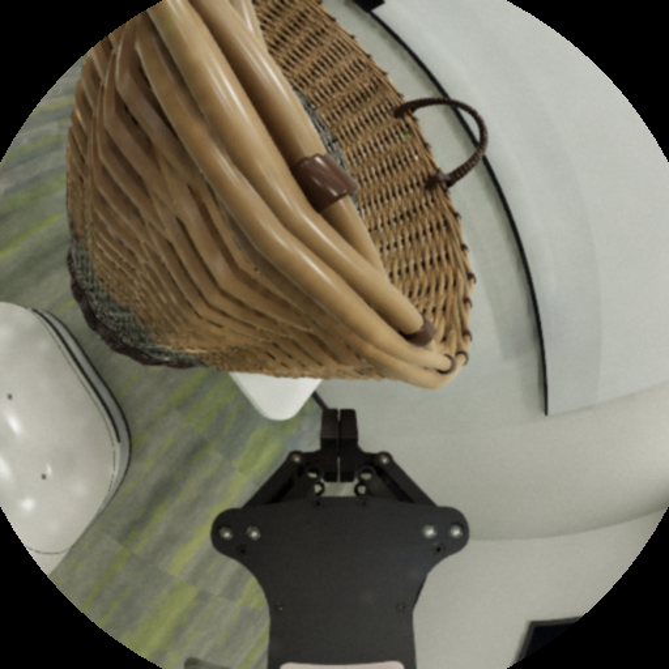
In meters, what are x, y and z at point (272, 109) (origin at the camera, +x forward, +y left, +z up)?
(0.021, 0.007, 0.025)

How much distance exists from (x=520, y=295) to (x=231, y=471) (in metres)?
1.07

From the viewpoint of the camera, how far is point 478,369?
0.73m

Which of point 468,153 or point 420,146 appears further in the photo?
point 468,153

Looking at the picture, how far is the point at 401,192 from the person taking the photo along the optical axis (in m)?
0.28

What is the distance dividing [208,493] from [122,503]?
1.019 feet

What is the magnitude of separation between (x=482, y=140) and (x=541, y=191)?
0.35m

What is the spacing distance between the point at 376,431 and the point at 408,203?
108.8cm

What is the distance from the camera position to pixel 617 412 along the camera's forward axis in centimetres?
52.0

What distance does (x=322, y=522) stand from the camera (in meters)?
0.07

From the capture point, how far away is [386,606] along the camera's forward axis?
4.4 cm

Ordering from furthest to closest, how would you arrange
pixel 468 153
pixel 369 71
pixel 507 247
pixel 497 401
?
1. pixel 497 401
2. pixel 507 247
3. pixel 468 153
4. pixel 369 71

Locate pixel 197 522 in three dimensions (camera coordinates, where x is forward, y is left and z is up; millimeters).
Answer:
(631, 464, -637)

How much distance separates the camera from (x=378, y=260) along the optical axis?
1.58 inches

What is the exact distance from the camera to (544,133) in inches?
11.76

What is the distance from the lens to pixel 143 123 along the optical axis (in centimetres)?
2.3

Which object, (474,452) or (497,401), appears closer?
(497,401)
